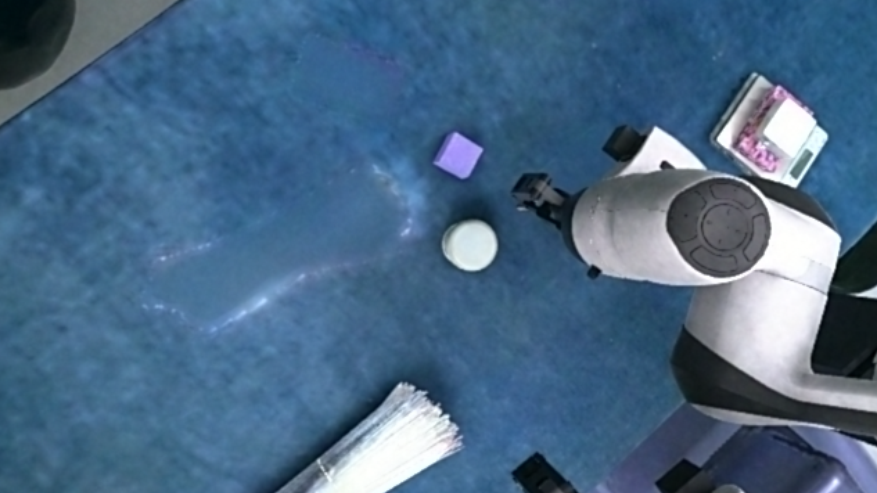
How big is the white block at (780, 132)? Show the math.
Physical size ≈ 5.9 cm
Endpoints: (770, 150), (798, 106)
Size in the image = sqrt((798 - 770)^2 + (150 - 106)^2) = 52 px
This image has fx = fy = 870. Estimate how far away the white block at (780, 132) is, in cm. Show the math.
Distance from the camera = focal length * physical size / size in the image = 870 * 5.9 / 52 = 98.7 cm
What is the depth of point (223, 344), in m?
0.917
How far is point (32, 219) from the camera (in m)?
0.870
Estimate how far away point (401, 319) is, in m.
0.963
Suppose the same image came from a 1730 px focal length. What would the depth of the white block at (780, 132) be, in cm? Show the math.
Distance from the camera = focal length * physical size / size in the image = 1730 * 5.9 / 52 = 196.3 cm
